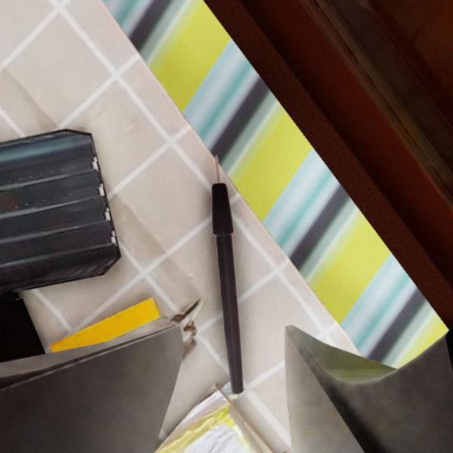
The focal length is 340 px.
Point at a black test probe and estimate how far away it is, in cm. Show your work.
Pixel: (225, 261)
Endpoints: (217, 157), (235, 393)
Span in pixels = √((235 − 217)² + (393 − 157)²) = 237 px
Real span ≈ 11.0 cm
Distance from the camera = focal length × real span / span in pixels = 340 × 11.0 / 237 = 15.8 cm
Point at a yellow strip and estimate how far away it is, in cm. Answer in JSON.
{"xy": [101, 330], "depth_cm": 16.1}
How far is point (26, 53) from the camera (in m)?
0.156
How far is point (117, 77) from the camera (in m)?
0.157
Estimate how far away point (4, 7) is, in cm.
15.5
